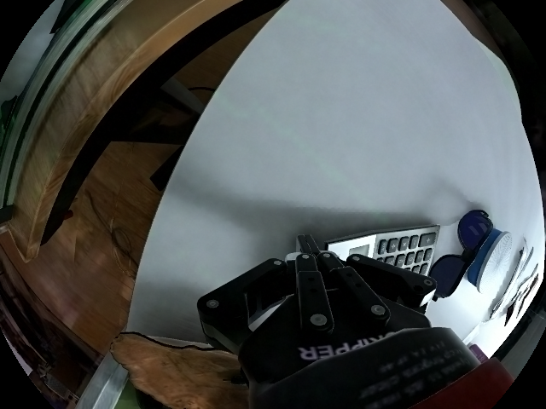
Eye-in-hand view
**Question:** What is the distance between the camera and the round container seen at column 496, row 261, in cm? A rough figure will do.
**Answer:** It's roughly 16 cm from the lens.

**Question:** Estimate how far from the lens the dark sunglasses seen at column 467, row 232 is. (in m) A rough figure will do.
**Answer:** Approximately 0.16 m.

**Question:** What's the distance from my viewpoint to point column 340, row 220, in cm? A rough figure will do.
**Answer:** 17 cm.

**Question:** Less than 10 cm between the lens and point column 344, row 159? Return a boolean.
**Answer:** false

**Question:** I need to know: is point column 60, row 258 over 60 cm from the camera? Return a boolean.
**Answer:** true

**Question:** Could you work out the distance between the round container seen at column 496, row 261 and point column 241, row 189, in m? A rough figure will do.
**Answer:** Straight line: 0.37 m.

